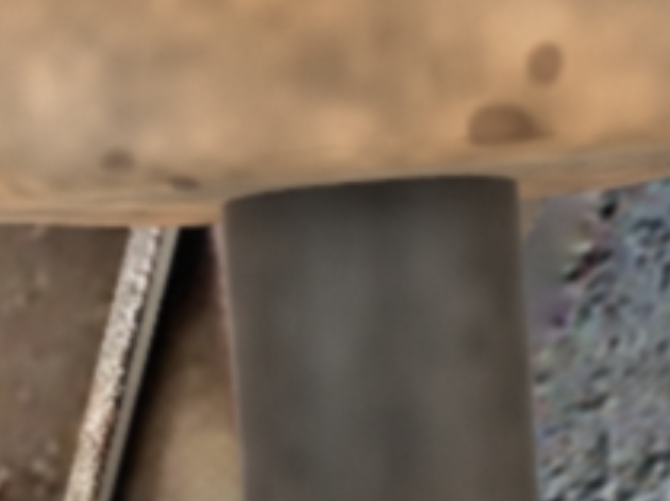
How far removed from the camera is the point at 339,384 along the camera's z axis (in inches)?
2.64

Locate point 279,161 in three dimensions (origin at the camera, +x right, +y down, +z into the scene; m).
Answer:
(-0.003, -0.005, 0.061)

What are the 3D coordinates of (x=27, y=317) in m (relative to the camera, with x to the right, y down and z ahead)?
(-0.052, 0.012, 0.169)

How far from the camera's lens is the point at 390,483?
0.066 metres

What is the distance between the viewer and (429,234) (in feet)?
0.222

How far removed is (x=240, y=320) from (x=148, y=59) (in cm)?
2.1

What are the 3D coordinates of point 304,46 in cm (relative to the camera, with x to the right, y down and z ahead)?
(-0.2, -1.2, 6.0)

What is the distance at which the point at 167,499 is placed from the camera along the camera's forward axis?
6.40 inches

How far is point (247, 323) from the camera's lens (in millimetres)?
72

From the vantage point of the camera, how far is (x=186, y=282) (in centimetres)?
16.6

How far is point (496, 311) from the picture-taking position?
70mm

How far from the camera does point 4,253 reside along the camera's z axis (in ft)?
0.561

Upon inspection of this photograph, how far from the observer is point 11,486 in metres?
0.166
